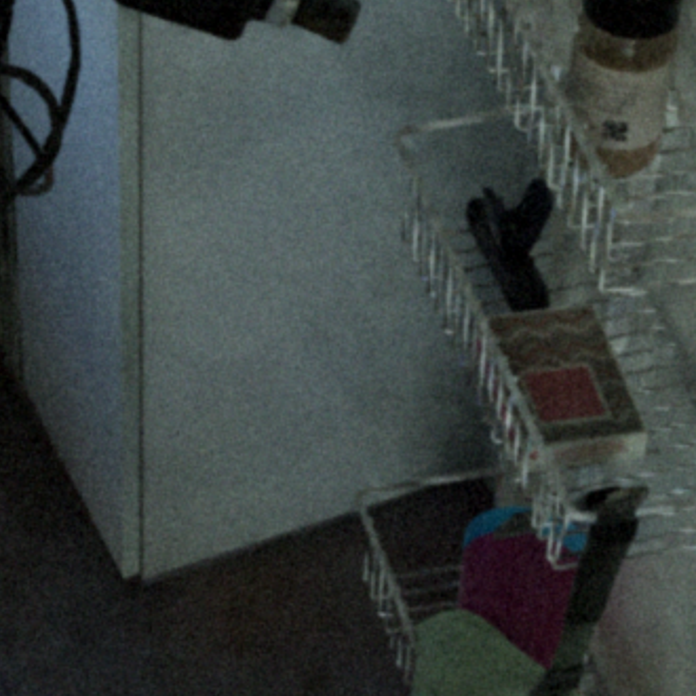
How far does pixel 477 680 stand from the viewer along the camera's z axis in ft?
5.072

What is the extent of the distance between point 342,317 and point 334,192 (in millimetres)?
164

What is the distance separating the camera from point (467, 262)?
2.564m

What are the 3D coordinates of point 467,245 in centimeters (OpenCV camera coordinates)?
(11.1, -9.5, 254.7)

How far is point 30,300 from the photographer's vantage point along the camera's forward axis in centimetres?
270.3

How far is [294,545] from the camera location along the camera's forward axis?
272.5 cm

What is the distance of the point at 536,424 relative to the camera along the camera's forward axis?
1369 mm

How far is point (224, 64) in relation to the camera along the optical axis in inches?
88.63

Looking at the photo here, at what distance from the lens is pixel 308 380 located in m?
2.583

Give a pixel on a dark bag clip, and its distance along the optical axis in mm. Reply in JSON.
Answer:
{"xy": [503, 252], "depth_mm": 1440}

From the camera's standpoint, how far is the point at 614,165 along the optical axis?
4.040ft

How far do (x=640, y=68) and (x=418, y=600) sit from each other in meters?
1.542

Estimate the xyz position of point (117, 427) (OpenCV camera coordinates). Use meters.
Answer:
(-0.211, 0.072, 2.526)
